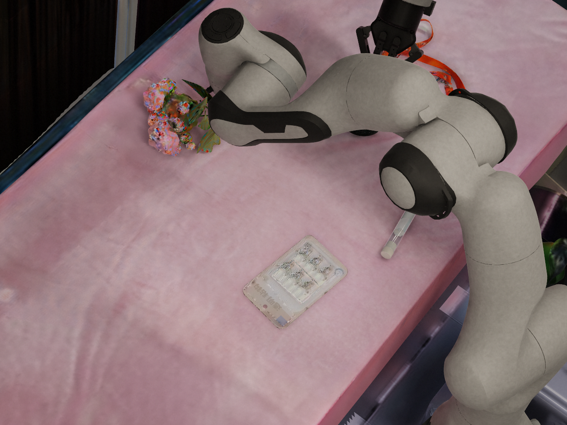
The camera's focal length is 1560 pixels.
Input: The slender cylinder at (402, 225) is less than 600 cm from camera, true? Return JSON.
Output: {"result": true}
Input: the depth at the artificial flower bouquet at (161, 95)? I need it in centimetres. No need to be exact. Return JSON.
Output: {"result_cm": 278}
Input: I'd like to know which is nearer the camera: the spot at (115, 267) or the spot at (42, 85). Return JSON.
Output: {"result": "spot at (115, 267)"}
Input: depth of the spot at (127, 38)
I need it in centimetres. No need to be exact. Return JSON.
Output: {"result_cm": 360}
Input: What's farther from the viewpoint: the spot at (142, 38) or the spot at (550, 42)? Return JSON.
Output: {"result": "spot at (142, 38)"}
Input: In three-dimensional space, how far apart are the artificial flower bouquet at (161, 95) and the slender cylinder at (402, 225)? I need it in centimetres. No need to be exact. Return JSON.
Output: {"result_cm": 49}
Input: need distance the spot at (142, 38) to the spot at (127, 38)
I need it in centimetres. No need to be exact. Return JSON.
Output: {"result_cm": 4}
